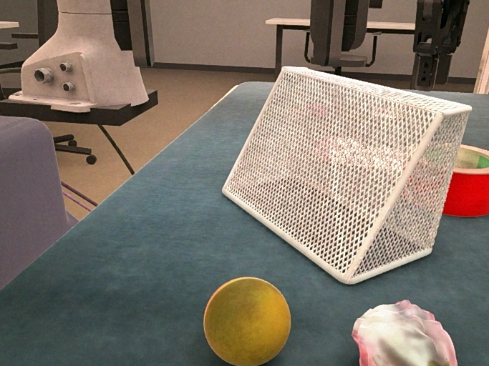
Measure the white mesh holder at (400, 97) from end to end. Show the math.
Real span ~ 15.6 cm
Edge pixels: (315, 262), (365, 82)
Span in pixels = sqrt((365 - 315)**2 + (262 - 82)**2) = 187 px
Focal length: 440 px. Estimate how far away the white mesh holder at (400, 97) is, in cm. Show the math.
Depth = focal length * real span / span in pixels = 440 * 15.6 / 187 = 36.7 cm
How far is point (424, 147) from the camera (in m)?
0.30
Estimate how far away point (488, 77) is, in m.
1.11
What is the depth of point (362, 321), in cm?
23.3
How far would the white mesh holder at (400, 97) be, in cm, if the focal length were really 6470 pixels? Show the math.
Depth = focal length * real span / span in pixels = 6470 * 15.6 / 187 = 539.7 cm
